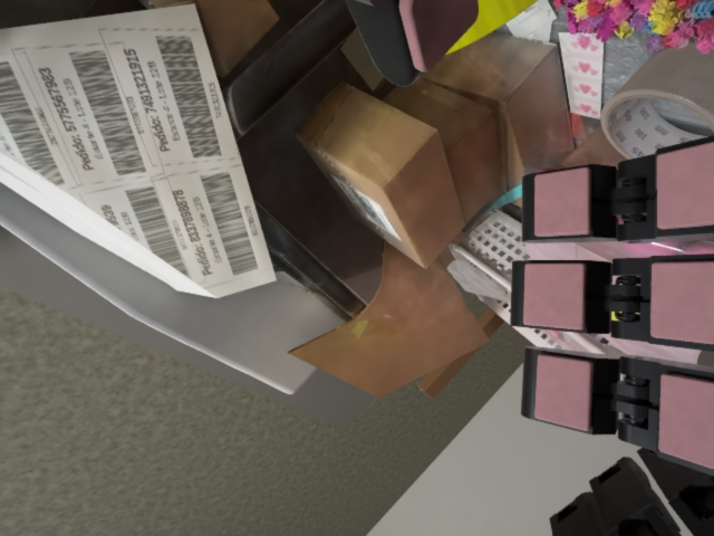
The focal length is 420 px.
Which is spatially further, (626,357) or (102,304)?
(102,304)

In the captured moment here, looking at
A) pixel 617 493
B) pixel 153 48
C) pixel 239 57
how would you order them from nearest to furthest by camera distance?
pixel 617 493
pixel 153 48
pixel 239 57

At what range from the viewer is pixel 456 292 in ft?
2.063

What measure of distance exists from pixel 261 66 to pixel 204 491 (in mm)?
1012

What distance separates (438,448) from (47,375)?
143.4 centimetres

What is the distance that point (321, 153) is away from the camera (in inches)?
14.54

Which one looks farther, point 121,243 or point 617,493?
point 121,243

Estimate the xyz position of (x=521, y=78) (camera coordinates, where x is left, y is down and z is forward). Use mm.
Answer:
(-143, -165, 364)

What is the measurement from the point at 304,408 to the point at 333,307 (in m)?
0.653

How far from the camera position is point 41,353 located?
63.1cm

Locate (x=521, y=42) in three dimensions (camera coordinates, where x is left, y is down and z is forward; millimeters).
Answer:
(-151, -207, 384)

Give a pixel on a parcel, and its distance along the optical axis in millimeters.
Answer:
[423,207], 381 millimeters

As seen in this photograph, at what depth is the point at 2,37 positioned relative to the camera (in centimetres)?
26.8

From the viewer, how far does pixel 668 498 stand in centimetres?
21.0

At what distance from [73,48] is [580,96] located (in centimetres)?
41.5

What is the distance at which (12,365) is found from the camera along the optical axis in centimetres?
61.6

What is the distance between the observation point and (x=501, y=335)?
4.920 ft

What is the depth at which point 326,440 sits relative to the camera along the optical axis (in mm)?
1192
